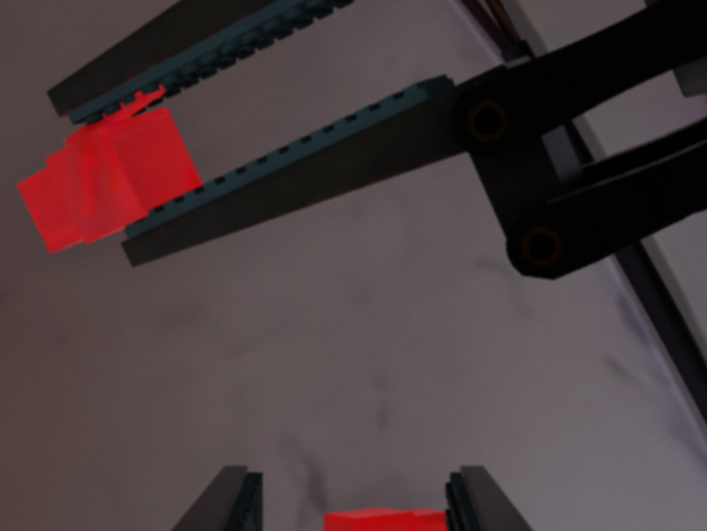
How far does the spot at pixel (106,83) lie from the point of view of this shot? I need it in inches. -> 6.9
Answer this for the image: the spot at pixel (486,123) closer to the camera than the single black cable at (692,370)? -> Yes
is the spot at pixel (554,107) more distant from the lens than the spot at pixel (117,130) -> No
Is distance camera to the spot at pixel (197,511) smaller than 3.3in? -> No
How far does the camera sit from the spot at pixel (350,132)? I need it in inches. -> 6.6
